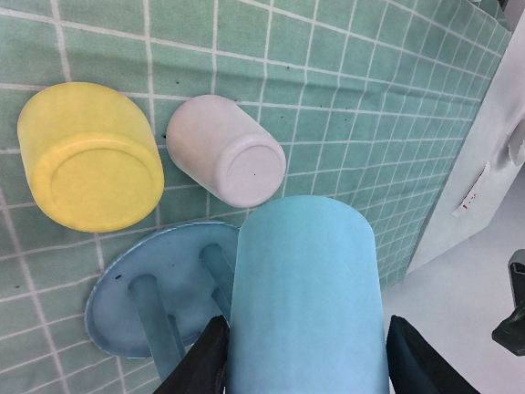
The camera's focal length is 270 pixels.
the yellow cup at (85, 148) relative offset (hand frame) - Left by 10 centimeters, then up by 7 centimeters, then forward by 4 centimeters.
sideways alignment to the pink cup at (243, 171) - Left by 4 centimeters.
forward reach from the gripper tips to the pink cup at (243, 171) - 9 centimeters.
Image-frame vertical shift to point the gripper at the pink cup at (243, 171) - Up.
